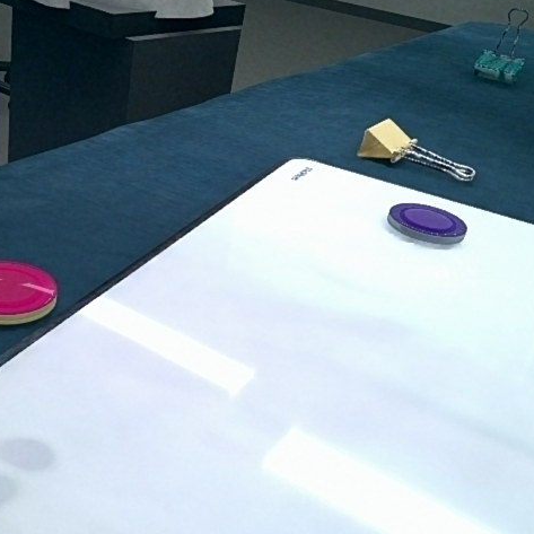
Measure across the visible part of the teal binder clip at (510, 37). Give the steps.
Physical span: about 5.6 cm
Edge pixels: (492, 78), (524, 10)
Span in pixels = sqrt((524 - 492)^2 + (78 - 10)^2) = 75 px
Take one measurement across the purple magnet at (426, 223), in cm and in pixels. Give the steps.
Physical span: about 3.0 cm
Edge pixels: (388, 214), (466, 233)
Span in pixels = sqrt((466 - 388)^2 + (233 - 214)^2) = 80 px
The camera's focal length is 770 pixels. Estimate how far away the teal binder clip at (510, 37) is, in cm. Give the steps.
Depth = focal length * physical span / span in pixels = 770 * 5.6 / 75 = 57.5 cm
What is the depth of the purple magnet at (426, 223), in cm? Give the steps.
Depth = focal length * physical span / span in pixels = 770 * 3.0 / 80 = 28.9 cm
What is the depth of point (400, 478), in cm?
17.9
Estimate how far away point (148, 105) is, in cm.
62.4
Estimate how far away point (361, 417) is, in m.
0.198
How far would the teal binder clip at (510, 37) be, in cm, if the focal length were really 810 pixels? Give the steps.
Depth = focal length * physical span / span in pixels = 810 * 5.6 / 75 = 60.5 cm
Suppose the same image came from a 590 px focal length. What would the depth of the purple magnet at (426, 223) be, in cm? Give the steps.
Depth = focal length * physical span / span in pixels = 590 * 3.0 / 80 = 22.1 cm
